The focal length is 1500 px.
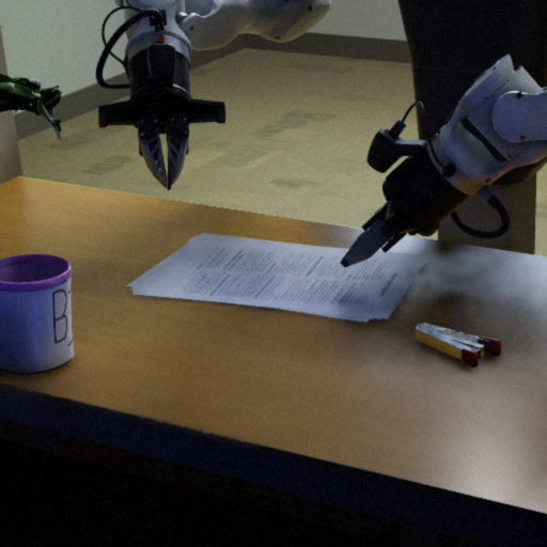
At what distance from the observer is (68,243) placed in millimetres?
1867

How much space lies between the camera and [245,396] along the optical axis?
1.433m

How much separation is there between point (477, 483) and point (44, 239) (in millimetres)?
803

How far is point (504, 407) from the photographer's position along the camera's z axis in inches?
54.86

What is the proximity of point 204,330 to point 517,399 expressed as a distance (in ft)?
1.170

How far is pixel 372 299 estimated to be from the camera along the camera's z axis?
5.415ft

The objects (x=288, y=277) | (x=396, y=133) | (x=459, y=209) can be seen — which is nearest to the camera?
(x=396, y=133)

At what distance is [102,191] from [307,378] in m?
0.688

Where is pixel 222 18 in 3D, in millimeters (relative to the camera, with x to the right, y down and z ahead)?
(-63, -319, 1877)

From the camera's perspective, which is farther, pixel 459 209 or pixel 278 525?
pixel 459 209

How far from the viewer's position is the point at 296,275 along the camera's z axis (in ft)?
5.673

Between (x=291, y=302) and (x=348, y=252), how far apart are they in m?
0.086

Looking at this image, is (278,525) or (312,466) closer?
(312,466)

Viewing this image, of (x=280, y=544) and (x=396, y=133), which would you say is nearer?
(x=280, y=544)

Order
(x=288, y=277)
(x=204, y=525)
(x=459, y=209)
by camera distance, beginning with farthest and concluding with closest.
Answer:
1. (x=459, y=209)
2. (x=288, y=277)
3. (x=204, y=525)

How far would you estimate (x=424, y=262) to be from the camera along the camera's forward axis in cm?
175.6

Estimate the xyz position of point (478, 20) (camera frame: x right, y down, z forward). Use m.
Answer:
(0.235, -0.290, 1.721)

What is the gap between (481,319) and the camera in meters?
1.592

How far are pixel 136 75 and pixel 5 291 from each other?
394mm

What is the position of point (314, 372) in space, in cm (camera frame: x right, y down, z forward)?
(4.1, 9.8, 148.1)

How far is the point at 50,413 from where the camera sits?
1417mm

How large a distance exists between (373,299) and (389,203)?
0.115m

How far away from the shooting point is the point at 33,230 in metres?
1.918
